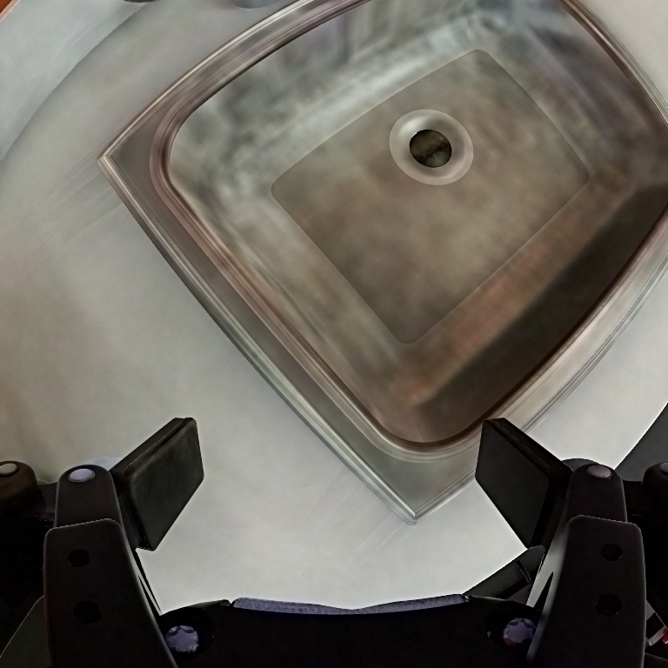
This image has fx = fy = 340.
Is the point at <101, 289> less than 30 centimetres away from where the picture was taken? (Y/N) Y
So how far away from us is the point at <5, 286> in this picture, in centimeters? A rough figure will do. 20 centimetres
Please tell me the depth of the point at <46, 459> as seen from the camera. (Unit: centimeters) A rough figure will do. 22 centimetres
